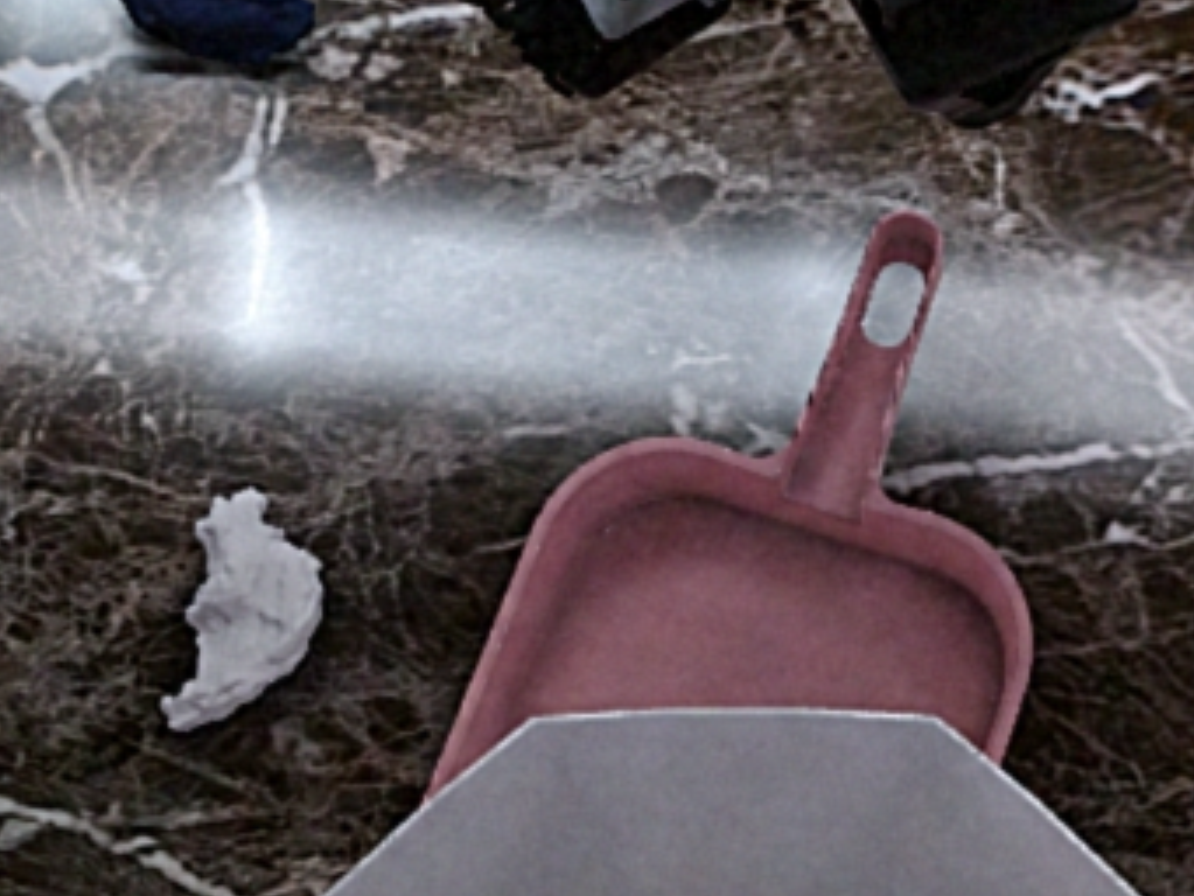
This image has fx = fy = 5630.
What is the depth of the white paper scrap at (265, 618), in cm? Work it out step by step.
Actual span ≈ 3.4 cm
Edge pixels: (195, 605), (314, 628)
Apparent span = sqrt((314 - 195)^2 + (628 - 605)^2) = 121 px
Distance = focal length * actual span / apparent span = 5630 * 3.4 / 121 = 158.2 cm
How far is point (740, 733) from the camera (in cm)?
121.0
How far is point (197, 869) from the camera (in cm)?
149.3
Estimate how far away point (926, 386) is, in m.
1.56
